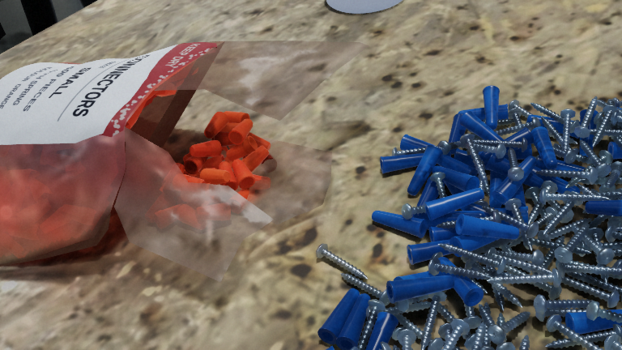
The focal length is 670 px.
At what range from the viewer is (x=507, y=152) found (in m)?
0.348

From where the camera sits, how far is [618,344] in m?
0.250

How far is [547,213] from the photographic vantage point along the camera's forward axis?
1.027 feet

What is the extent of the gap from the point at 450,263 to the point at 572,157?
94mm

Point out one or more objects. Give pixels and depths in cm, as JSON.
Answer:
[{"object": "blue anchor", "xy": [346, 341], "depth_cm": 28.1}, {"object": "screw", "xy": [605, 256], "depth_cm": 28.0}]

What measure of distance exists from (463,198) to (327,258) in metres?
0.070

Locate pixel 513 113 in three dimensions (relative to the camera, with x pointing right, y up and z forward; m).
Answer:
(0.115, 0.035, 0.380)

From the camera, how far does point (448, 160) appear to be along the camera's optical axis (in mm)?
352

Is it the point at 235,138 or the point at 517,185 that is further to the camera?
the point at 235,138

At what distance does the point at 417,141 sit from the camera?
1.213 feet

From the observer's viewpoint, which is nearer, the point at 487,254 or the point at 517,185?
the point at 487,254

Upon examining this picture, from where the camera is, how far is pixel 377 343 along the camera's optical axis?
272 millimetres

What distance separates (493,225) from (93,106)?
0.659 feet

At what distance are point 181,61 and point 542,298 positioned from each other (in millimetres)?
219

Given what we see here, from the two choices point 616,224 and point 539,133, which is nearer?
point 616,224

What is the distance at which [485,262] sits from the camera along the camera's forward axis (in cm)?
28.6

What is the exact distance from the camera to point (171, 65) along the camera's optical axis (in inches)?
14.16

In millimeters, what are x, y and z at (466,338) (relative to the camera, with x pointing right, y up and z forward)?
(63, -66, 270)
